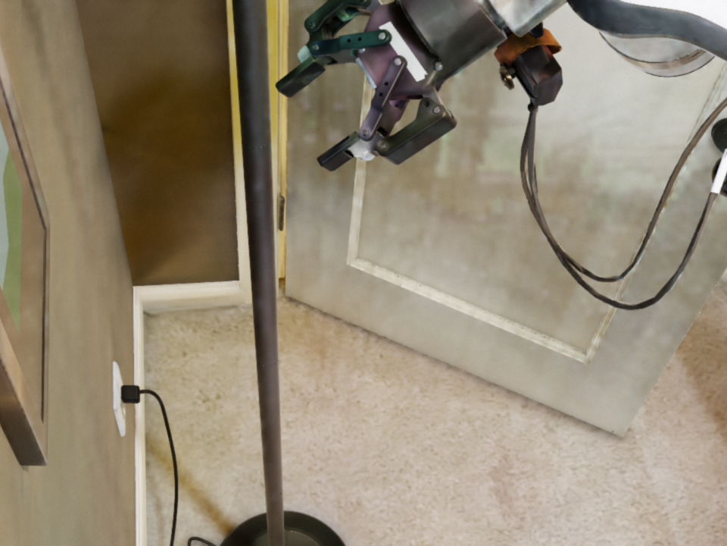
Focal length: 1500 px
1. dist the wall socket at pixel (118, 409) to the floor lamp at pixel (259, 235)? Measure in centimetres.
79
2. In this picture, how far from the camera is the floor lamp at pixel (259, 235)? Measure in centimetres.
124
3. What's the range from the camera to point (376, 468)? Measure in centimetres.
237
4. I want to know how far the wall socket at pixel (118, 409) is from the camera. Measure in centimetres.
197
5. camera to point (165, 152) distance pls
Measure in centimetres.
204
